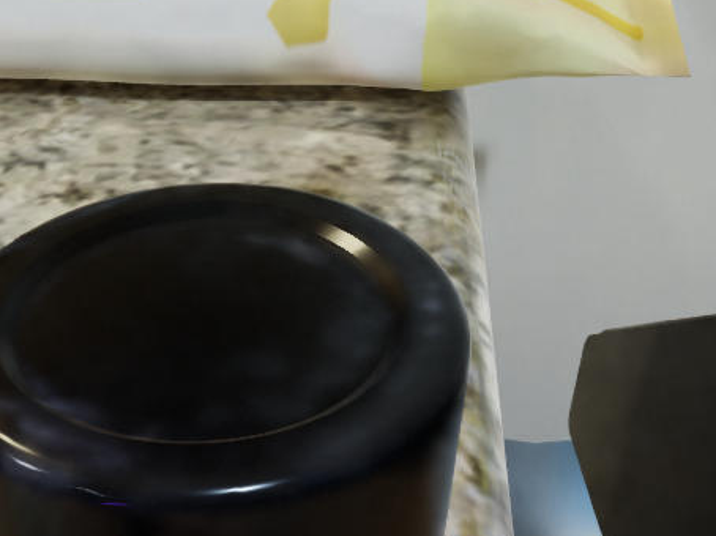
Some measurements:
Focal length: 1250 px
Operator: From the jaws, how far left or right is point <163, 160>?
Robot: 1.4 centimetres to the left
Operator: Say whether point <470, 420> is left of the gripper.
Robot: no
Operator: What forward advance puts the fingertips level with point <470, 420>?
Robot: 10.4 centimetres
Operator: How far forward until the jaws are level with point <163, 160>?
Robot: 22.2 centimetres
